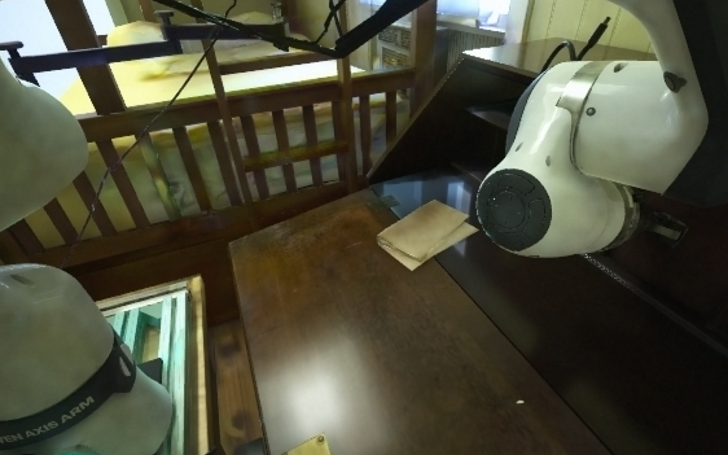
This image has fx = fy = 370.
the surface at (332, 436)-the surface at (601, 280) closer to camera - the surface at (332, 436)
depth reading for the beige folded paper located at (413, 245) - 0.652 m
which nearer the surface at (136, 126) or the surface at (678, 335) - the surface at (678, 335)
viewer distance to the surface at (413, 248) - 0.647 m
